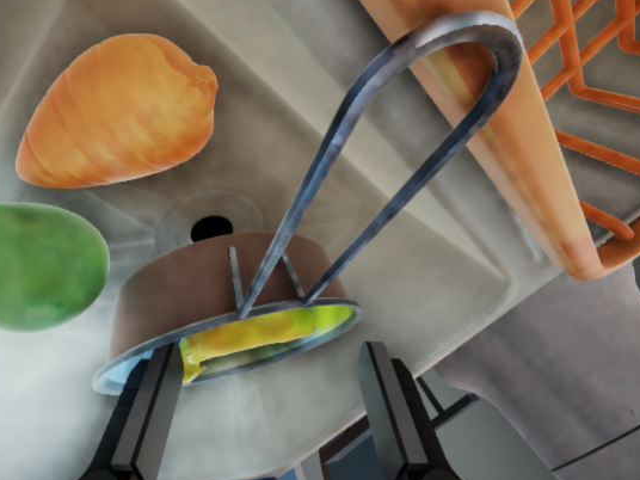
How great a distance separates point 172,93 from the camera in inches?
2.11

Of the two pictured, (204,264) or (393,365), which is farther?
(393,365)

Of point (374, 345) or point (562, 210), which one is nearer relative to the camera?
point (562, 210)

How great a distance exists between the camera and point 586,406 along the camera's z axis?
7.41 inches

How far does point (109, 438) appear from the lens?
0.08m

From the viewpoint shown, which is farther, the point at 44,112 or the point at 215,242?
the point at 215,242

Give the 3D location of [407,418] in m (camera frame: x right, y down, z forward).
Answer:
(0.022, 0.050, 0.100)

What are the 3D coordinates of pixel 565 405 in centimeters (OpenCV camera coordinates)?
(12.1, 8.2, 19.4)

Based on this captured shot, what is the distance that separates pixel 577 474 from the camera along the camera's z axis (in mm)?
196

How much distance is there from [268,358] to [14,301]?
0.12 m

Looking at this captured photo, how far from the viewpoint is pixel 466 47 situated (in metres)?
0.03

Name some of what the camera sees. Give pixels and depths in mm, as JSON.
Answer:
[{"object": "orange carrot", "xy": [153, 81], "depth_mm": 51}, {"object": "metal pan", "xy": [256, 263], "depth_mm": 87}, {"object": "green lime", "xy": [49, 287], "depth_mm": 66}]

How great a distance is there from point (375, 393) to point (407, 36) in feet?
0.36

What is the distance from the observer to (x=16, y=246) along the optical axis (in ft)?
0.19

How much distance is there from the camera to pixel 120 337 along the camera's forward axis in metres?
0.08

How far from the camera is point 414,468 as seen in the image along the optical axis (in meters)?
0.09

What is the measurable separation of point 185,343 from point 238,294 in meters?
0.07

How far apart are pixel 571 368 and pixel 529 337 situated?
0.065 ft
